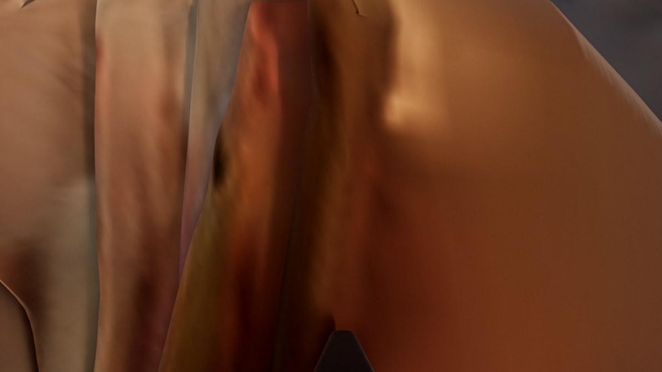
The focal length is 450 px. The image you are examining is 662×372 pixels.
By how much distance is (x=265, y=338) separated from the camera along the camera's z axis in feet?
0.389

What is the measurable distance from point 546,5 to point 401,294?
0.133 m

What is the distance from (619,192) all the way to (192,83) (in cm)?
16.6

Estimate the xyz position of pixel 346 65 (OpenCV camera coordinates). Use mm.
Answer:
(3, -27, 102)

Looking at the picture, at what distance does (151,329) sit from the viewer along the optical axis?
0.131m

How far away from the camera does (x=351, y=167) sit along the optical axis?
105 mm

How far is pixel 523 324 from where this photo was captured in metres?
0.141

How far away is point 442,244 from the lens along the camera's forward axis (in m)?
0.124

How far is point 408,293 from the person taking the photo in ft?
0.391

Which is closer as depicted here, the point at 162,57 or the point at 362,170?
the point at 362,170

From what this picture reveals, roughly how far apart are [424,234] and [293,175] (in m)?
0.039

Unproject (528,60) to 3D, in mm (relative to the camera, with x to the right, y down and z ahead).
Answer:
(62, -40, 142)

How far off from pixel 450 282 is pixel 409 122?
47 millimetres

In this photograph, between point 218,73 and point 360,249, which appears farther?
point 218,73

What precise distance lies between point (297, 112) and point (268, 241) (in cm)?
3.6

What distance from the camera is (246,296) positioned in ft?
0.382

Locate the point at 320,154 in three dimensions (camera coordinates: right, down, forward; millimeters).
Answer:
(-2, -7, 107)

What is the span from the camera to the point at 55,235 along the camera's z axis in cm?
12.7

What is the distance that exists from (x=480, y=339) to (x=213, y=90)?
0.352ft

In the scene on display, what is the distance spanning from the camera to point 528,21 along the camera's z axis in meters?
0.150

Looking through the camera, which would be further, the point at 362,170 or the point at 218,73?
the point at 218,73
